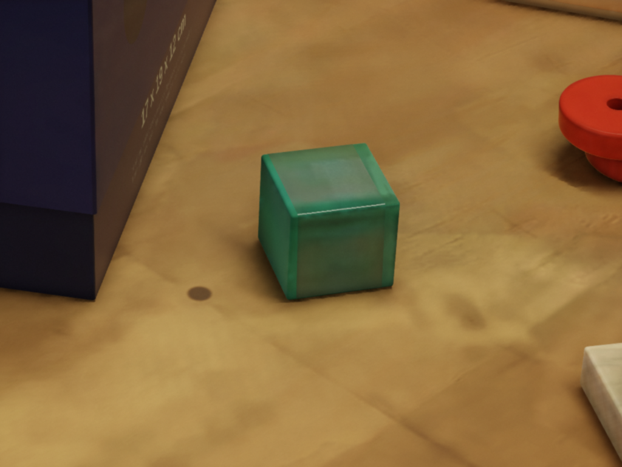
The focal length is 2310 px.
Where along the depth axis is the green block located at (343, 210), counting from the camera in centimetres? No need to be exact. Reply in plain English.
From the viewpoint of this photo, the green block located at (343, 210) is 65 cm away.
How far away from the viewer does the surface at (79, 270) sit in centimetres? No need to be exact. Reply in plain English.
The camera sees the surface at (79, 270) at a depth of 66 cm.
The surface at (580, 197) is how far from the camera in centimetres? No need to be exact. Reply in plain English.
The surface at (580, 197) lies at roughly 72 cm from the camera.
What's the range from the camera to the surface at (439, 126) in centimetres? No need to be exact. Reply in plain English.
Seen from the camera, the surface at (439, 126) lies at a depth of 75 cm.
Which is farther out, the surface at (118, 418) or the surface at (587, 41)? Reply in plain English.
In this photo, of the surface at (118, 418) and the surface at (587, 41), the more distant one is the surface at (587, 41).
